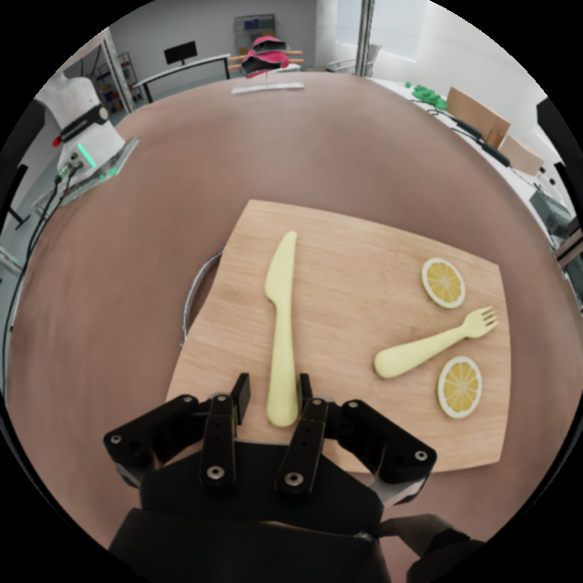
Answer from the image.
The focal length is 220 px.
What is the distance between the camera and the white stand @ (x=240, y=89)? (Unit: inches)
21.1 in
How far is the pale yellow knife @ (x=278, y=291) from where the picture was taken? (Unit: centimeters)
18.6 cm
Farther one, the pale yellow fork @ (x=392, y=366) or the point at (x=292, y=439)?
the pale yellow fork @ (x=392, y=366)
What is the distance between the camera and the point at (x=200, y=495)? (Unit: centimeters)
4.5 cm
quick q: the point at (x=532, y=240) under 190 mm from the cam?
no
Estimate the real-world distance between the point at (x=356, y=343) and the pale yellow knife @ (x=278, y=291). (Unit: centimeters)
7.8 cm
